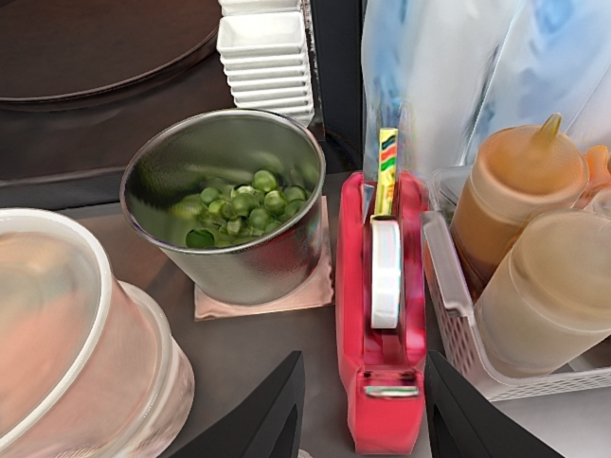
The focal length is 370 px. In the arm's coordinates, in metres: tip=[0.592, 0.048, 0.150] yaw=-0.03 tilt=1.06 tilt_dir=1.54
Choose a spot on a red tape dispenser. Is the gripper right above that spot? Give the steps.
Red tape dispenser: at (368, 252)
Where the gripper would land: (362, 436)
Gap right in the picture: about 0.005 m
Gap up in the picture: about 0.158 m
Picture right, in the arm's axes = (cos(yaw), sin(yaw)) = (cos(-0.03), sin(-0.03)) = (1.000, -0.030)
Picture up, in the arm's axes = (-sin(yaw), cos(yaw)) = (0.030, 1.000)
Move = gap right * picture right + gap up * picture up = 0.005 * (1.000, -0.030) + 0.158 * (0.030, 1.000) = (0.010, 0.158) m
Goal = tip + move = (0.592, 0.048) + (0.010, 0.158) = (0.602, 0.206) m
Length of the move = sqrt(0.010^2 + 0.158^2) = 0.158 m
Lined up (within 0.02 m)? 0.158 >= 0.02, so no
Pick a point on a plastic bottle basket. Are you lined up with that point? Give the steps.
Plastic bottle basket: at (438, 267)
Where the gripper would land: (362, 436)
Gap right in the picture: about 0.047 m
Gap up in the picture: about 0.089 m
Picture right, in the arm's axes = (cos(yaw), sin(yaw)) = (cos(-0.03), sin(-0.03)) = (1.000, -0.030)
Picture up, in the arm's axes = (-sin(yaw), cos(yaw)) = (0.030, 1.000)
Move = gap right * picture right + gap up * picture up = 0.047 * (1.000, -0.030) + 0.089 * (0.030, 1.000) = (0.050, 0.088) m
Goal = tip + move = (0.592, 0.048) + (0.050, 0.088) = (0.642, 0.136) m
Length of the move = sqrt(0.050^2 + 0.088^2) = 0.101 m
Lined up (within 0.02 m)? 0.101 >= 0.02, so no
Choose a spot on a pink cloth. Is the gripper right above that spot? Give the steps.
Pink cloth: at (316, 291)
Where the gripper would land: (362, 436)
Gap right in the picture: about -0.044 m
Gap up in the picture: about 0.133 m
Picture right, in the arm's axes = (cos(yaw), sin(yaw)) = (cos(-0.03), sin(-0.03)) = (1.000, -0.030)
Picture up, in the arm's axes = (-sin(yaw), cos(yaw)) = (0.030, 1.000)
Move = gap right * picture right + gap up * picture up = -0.044 * (1.000, -0.030) + 0.133 * (0.030, 1.000) = (-0.040, 0.134) m
Goal = tip + move = (0.592, 0.048) + (-0.040, 0.134) = (0.552, 0.182) m
Length of the move = sqrt((-0.040)^2 + 0.134^2) = 0.140 m
Lined up (within 0.02 m)? 0.140 >= 0.02, so no
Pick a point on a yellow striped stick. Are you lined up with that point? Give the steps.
Yellow striped stick: at (385, 182)
Where the gripper would land: (362, 436)
Gap right in the picture: about 0.018 m
Gap up in the picture: about 0.185 m
Picture right, in the arm's axes = (cos(yaw), sin(yaw)) = (cos(-0.03), sin(-0.03)) = (1.000, -0.030)
Picture up, in the arm's axes = (-sin(yaw), cos(yaw)) = (0.030, 1.000)
Move = gap right * picture right + gap up * picture up = 0.018 * (1.000, -0.030) + 0.185 * (0.030, 1.000) = (0.024, 0.184) m
Goal = tip + move = (0.592, 0.048) + (0.024, 0.184) = (0.616, 0.232) m
Length of the move = sqrt(0.024^2 + 0.184^2) = 0.186 m
Lined up (within 0.02 m)? 0.186 >= 0.02, so no
